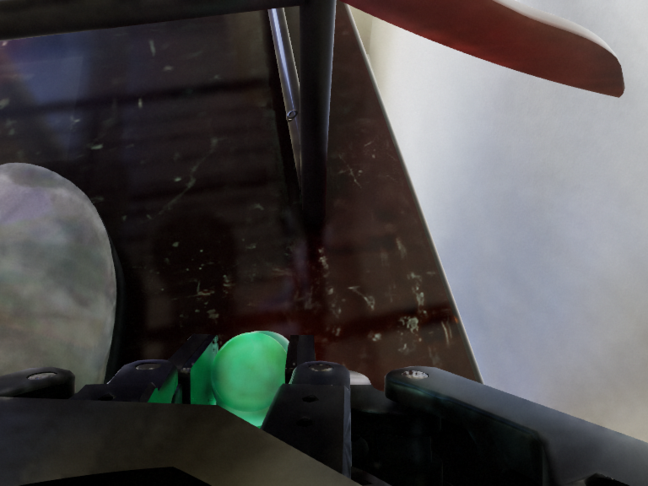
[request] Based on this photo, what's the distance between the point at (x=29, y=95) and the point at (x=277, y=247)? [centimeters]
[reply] 22.2
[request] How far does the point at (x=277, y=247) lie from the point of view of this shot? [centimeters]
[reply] 28.7
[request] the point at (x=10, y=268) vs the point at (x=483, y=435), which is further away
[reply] point at (x=10, y=268)
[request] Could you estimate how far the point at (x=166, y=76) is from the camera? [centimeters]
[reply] 36.3
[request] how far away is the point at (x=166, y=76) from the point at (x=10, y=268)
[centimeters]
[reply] 20.8
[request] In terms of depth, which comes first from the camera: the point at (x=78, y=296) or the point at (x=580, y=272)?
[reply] point at (x=78, y=296)
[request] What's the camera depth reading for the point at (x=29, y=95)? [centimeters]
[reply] 35.1
